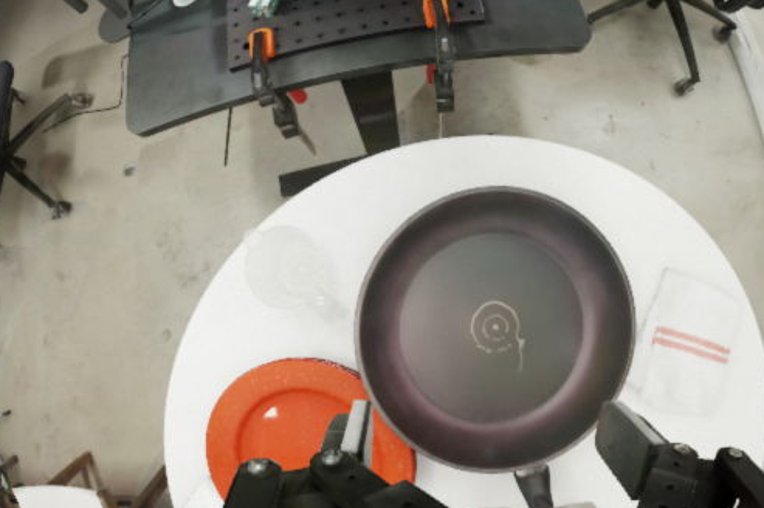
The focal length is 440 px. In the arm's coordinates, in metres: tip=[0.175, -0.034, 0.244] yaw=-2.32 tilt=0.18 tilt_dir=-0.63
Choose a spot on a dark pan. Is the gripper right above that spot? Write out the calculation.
Dark pan: at (496, 271)
Where the gripper would land: (437, 328)
Gap right in the picture ≈ 0.066 m
Gap up in the picture ≈ 0.068 m
Picture right, in the arm's axes = (cos(yaw), sin(yaw)) = (cos(-2.32), sin(-2.32)) = (-0.681, -0.732)
Picture up, in the arm's axes = (-sin(yaw), cos(yaw)) = (0.732, -0.681)
Move = gap right × picture right + gap up × picture up = 0.066 × (-0.681, -0.732) + 0.068 × (0.732, -0.681) = (0.005, -0.095) m
New position = tip + move = (0.175, -0.034) + (0.005, -0.095) = (0.180, -0.129) m
Length of the move = √(0.005² + (-0.095)²) = 0.095 m
Lined up (within 0.02 m)? 0.095 ≥ 0.02, so no
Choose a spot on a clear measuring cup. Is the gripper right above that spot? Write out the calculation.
Clear measuring cup: at (295, 271)
Where the gripper would land: (437, 328)
Gap right in the picture ≈ -0.170 m
Gap up in the picture ≈ 0.061 m
Picture right, in the arm's axes = (cos(yaw), sin(yaw)) = (cos(-2.32), sin(-2.32)) = (-0.681, -0.732)
Picture up, in the arm's axes = (-sin(yaw), cos(yaw)) = (0.732, -0.681)
Move = gap right × picture right + gap up × picture up = -0.170 × (-0.681, -0.732) + 0.061 × (0.732, -0.681) = (0.160, 0.083) m
New position = tip + move = (0.175, -0.034) + (0.160, 0.083) = (0.335, 0.049) m
Length of the move = √(0.160² + 0.083²) = 0.180 m
Lined up (within 0.02 m)? 0.180 ≥ 0.02, so no
